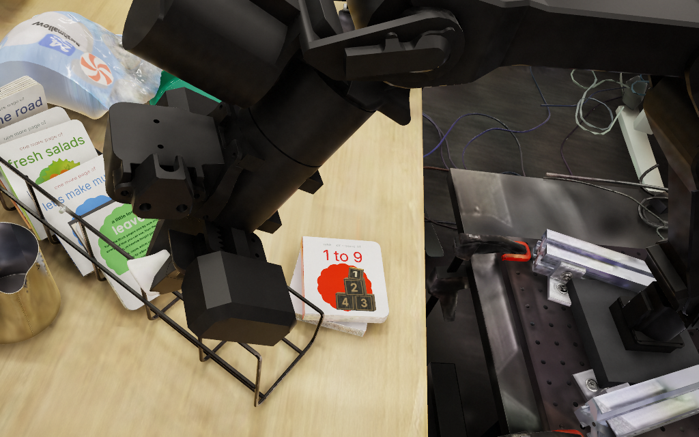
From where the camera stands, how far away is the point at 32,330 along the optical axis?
0.512 m

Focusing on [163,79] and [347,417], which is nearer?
[347,417]

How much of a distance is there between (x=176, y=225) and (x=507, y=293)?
0.484 metres

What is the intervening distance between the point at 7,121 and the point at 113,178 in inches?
14.94

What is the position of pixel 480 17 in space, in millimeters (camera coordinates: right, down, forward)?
(60, -93, 263)

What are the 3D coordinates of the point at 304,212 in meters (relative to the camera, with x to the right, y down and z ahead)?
(-0.055, -0.007, 0.688)

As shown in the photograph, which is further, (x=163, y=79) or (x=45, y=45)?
(x=163, y=79)

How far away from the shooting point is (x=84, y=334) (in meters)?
0.532

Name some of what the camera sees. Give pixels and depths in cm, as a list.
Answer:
- black wire basket (259, 359): 43.9 cm
- white book (328, 276): 60.2 cm
- marshmallow (155, 262): 38.4 cm

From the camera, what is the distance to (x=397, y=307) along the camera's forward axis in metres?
0.628

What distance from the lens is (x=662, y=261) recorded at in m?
0.580

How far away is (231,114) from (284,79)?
45 mm

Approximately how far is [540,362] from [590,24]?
469 mm

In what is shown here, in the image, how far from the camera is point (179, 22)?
24.0 cm

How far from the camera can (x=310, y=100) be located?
0.959 ft

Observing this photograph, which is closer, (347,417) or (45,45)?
(347,417)

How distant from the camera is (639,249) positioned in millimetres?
822

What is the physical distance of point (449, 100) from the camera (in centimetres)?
223.1
